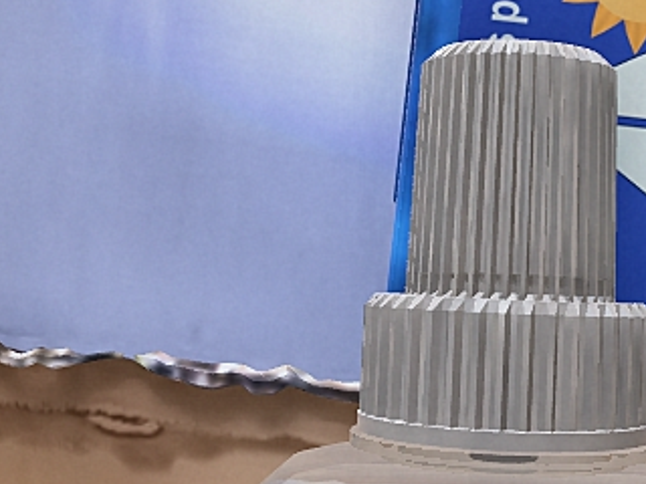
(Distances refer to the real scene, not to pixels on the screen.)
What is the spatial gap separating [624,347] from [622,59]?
49 mm

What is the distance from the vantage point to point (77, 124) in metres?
0.17

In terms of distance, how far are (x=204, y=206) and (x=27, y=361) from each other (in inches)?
1.22

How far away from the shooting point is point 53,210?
173mm

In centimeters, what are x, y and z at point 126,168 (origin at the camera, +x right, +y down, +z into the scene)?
(-2.6, -1.0, 17.2)

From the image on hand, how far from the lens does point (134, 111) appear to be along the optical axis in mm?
172

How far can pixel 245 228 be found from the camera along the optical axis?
170mm

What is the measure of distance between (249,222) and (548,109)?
79 millimetres

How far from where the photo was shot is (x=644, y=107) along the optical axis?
132mm

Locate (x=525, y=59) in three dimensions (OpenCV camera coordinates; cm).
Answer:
(1.6, -1.5, 9.6)

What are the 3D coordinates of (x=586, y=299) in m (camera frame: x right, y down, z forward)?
(0.021, 0.005, 0.096)

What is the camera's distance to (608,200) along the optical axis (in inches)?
3.91

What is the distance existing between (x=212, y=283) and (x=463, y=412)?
0.08 m

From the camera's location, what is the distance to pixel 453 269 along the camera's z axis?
0.320 feet

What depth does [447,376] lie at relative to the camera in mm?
93

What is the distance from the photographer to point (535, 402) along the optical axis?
0.09 m
